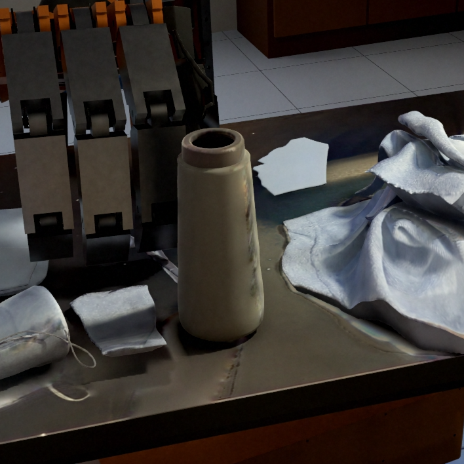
Compared to 30 millimetres, is the thread cone seen at (x=221, y=259) wider? (yes/no) -> yes
Determine the length of the thread cone seen at (x=221, y=259). Write numbers in words. -> one hundred twenty-seven millimetres
